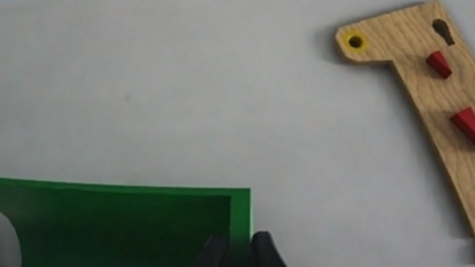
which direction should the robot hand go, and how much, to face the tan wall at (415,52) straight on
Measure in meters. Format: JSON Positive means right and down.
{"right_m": 0.115, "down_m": -0.056}
